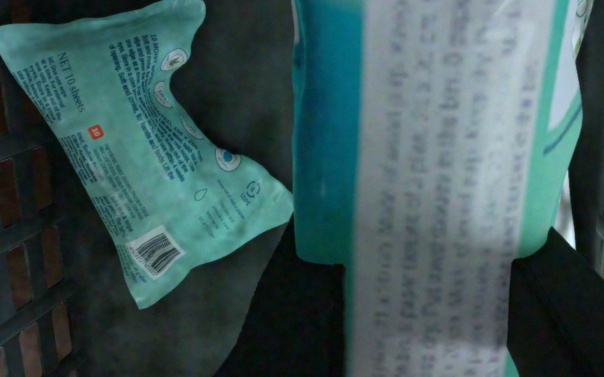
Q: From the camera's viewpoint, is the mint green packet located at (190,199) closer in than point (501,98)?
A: No.
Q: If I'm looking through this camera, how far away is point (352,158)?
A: 6.9 cm.
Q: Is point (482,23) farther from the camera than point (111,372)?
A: No.
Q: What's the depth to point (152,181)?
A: 29.7 cm.
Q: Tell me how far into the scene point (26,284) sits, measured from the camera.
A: 41.4 cm.
